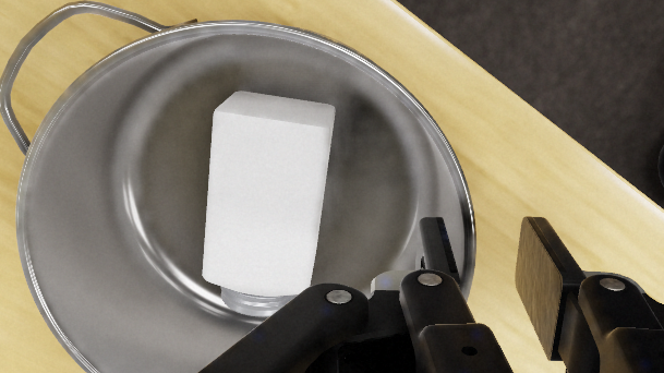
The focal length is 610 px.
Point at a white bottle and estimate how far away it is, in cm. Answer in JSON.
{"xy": [279, 143], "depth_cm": 17.3}
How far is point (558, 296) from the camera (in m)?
0.134
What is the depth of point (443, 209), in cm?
19.7
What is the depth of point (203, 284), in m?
0.226
